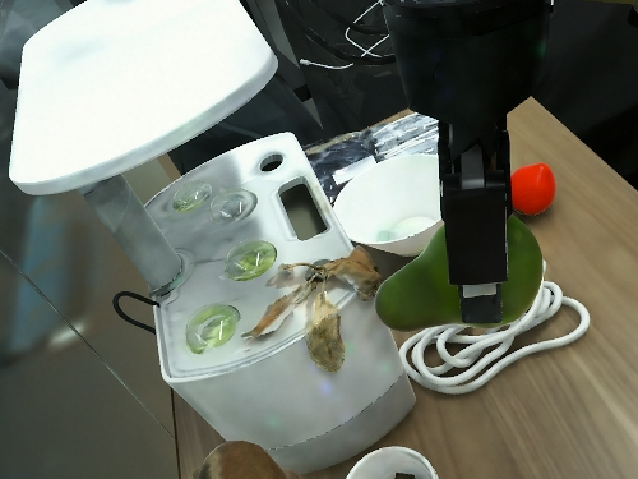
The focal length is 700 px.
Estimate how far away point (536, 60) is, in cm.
31.1
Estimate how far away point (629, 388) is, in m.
0.484
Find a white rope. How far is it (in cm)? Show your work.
Pixel: (528, 319)
Edges: (418, 382), (565, 296)
Size in pixels = sqrt((565 - 418)^2 + (382 - 296)^2) = 170 px
Physical size ≈ 13.2 cm
Distance = focal length * physical size / size in pixels = 700 * 13.2 / 170 = 54.4 cm
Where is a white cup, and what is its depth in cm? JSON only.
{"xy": [374, 474], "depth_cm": 45.8}
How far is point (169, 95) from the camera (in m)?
0.362
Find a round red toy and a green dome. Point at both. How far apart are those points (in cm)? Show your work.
Round red toy: pixel (536, 180), depth ≈ 60.3 cm
Green dome: pixel (209, 319), depth ≈ 46.5 cm
Difference in the image plane ≈ 28.6 cm
Depth difference = 60.3 - 46.5 = 13.8 cm
Straight-line distance = sqrt(difference in the image plane^2 + depth difference^2) = sqrt(28.6^2 + 13.8^2) = 31.8 cm
